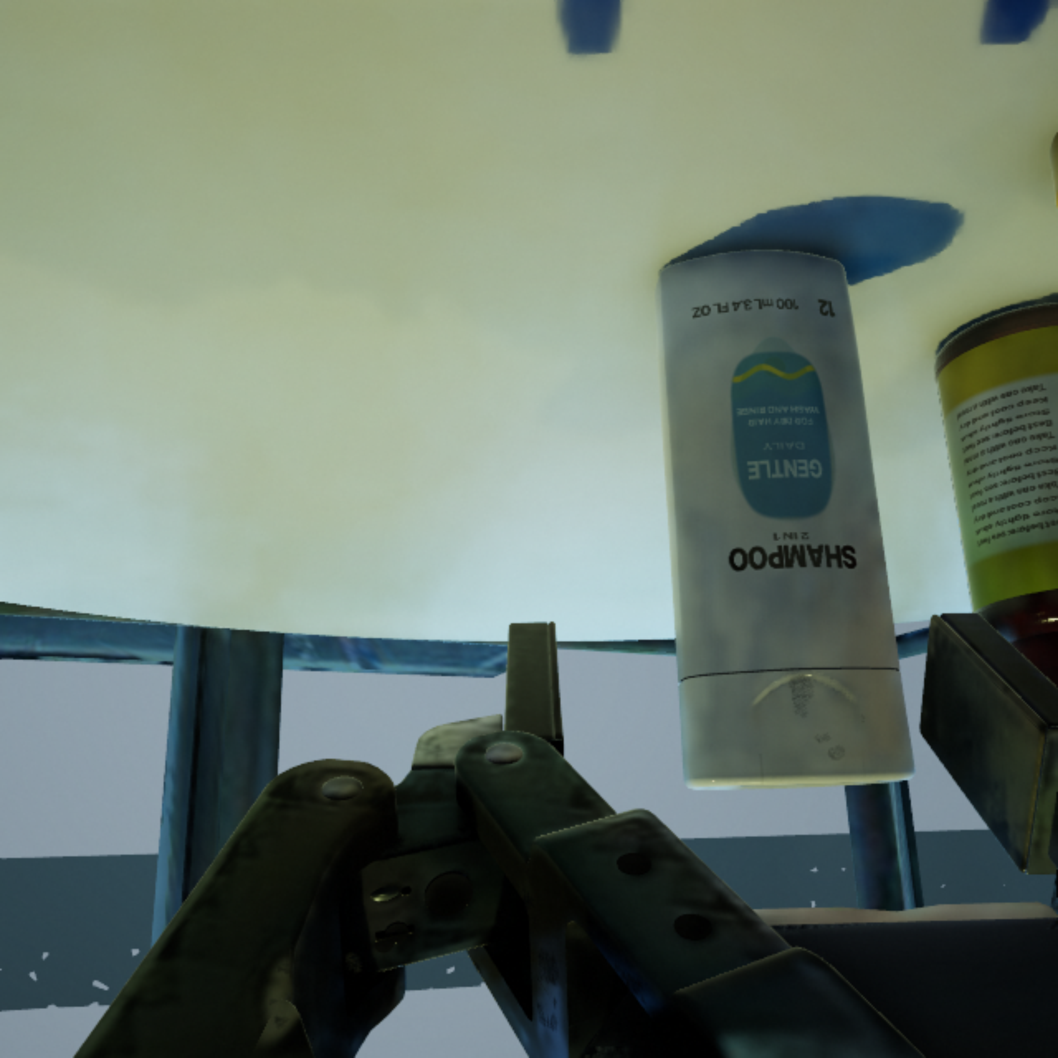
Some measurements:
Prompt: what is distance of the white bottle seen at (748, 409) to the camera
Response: 228 mm

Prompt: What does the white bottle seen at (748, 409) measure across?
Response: 45 mm

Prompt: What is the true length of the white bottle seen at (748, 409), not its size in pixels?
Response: 96 mm

